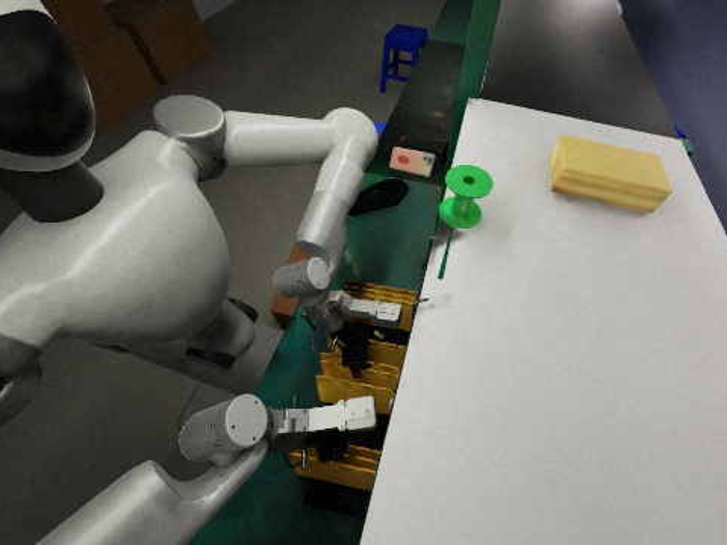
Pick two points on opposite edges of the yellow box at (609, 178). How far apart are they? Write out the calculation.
Actual size ≈ 10.5 cm
Opposite edges: (604, 204), (617, 147)
Size in the image = √((617 - 604)² + (204 - 147)²) = 58 px
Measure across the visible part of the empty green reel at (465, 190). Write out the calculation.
Actual size ≈ 9.3 cm
Opposite edges: (454, 227), (474, 166)
Size in the image = √((474 - 454)² + (227 - 166)²) = 64 px
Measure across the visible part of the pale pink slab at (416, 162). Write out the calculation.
Actual size ≈ 17.4 cm
Opposite edges: (390, 156), (433, 166)
Size in the image = √((433 - 390)² + (166 - 156)²) = 44 px
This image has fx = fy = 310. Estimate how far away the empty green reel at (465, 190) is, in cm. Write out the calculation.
Distance = focal length × actual size / size in the image = 310 × 9.3 / 64 = 45.0 cm
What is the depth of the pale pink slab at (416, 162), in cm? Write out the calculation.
Distance = focal length × actual size / size in the image = 310 × 17.4 / 44 = 122.6 cm
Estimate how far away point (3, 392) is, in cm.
34.6
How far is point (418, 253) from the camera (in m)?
1.029
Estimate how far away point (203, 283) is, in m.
0.521
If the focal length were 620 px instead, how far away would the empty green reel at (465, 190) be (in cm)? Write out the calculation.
Distance = focal length × actual size / size in the image = 620 × 9.3 / 64 = 90.1 cm
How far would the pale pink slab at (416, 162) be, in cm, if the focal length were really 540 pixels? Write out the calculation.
Distance = focal length × actual size / size in the image = 540 × 17.4 / 44 = 213.5 cm
